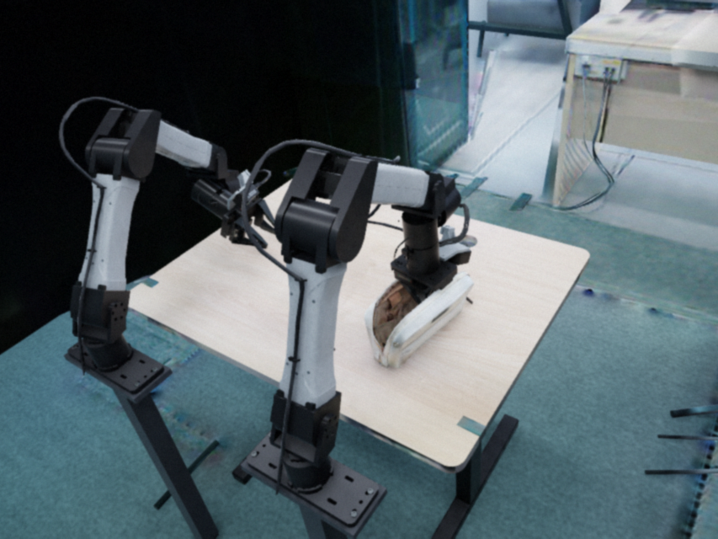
Estimate depth: the white pencil case @ (408, 323).
About 3 ft

Is pixel (521, 346) further back in the scene than pixel (717, 472)? (Y/N)
N

Tell me how far into the scene pixel (532, 275) sits, measured from the camera.
About 4 ft

Would you say pixel (276, 0) lies more than 4 ft from where the camera is? (Y/N)
Y

Now determine: pixel (338, 230) or pixel (460, 491), which is farther from the camera?
Pixel (460, 491)

camera to pixel (132, 227) distance pls
About 7 ft

